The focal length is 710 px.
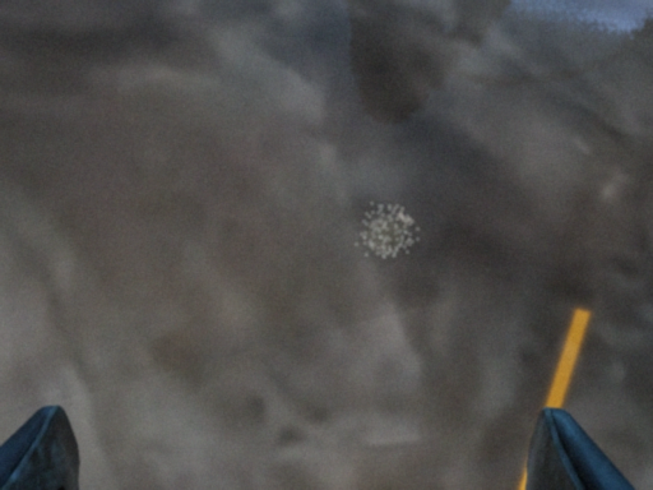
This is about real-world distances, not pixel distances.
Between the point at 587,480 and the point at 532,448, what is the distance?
0.070ft

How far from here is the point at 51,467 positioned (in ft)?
0.35

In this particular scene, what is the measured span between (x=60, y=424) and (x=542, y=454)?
75 millimetres

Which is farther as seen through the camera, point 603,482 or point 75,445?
point 75,445

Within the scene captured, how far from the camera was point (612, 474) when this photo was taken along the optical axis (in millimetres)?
97

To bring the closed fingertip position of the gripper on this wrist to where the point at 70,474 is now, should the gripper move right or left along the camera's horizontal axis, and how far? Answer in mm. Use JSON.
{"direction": "left", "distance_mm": 36}

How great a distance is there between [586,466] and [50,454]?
7.7 cm

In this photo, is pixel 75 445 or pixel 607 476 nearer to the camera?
pixel 607 476

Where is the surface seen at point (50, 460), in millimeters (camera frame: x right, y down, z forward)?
(-41, 32, 105)

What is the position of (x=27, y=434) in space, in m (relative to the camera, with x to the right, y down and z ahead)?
(-0.044, 0.028, 0.105)

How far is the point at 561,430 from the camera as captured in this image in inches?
4.19

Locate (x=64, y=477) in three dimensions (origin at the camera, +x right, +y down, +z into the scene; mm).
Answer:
(-40, 36, 109)

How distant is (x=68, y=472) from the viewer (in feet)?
0.37

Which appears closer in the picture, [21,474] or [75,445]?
[21,474]

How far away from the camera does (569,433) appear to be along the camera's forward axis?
0.11 metres

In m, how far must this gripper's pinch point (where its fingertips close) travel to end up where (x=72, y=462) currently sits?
0.04

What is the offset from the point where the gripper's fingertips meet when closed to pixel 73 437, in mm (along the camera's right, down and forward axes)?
(-37, 1, 3)

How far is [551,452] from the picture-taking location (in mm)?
103

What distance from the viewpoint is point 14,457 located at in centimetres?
10.0

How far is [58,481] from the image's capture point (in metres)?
0.11

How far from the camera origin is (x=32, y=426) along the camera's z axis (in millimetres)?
107
